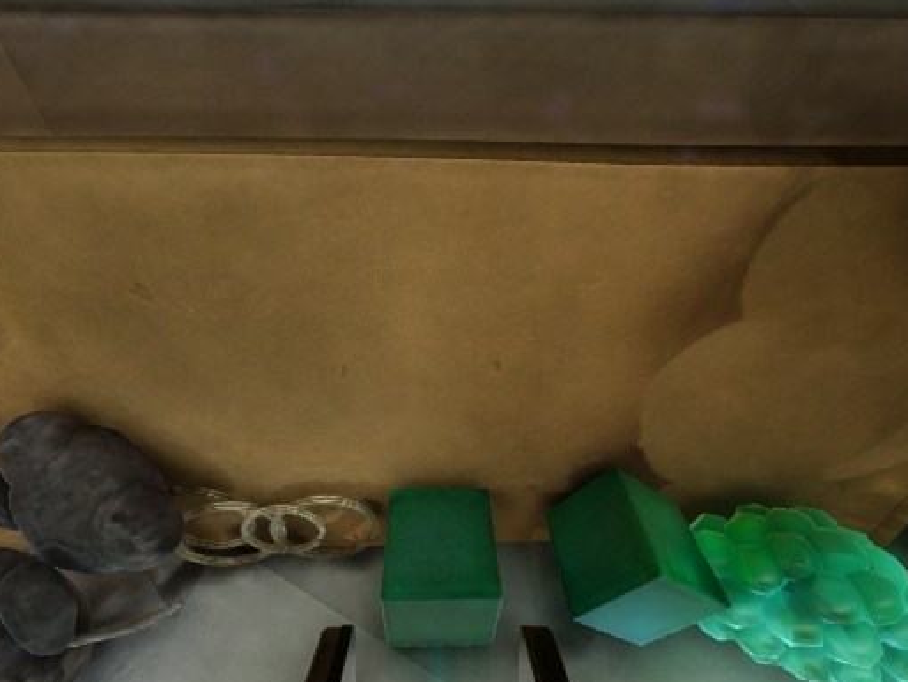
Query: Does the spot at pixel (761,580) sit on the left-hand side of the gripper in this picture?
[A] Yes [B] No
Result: B
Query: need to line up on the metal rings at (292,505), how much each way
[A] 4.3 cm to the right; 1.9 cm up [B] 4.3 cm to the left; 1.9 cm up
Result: B
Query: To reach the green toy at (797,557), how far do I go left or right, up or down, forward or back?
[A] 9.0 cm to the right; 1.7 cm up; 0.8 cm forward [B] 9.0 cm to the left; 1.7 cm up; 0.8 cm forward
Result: A
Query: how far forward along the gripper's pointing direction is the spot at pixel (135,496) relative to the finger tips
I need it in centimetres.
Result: 0.7 cm
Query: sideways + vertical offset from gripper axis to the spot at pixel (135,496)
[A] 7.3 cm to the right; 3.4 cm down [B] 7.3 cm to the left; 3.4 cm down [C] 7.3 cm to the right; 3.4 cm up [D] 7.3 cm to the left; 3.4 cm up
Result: D
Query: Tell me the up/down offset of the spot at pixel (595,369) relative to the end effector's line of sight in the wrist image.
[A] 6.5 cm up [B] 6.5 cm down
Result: A
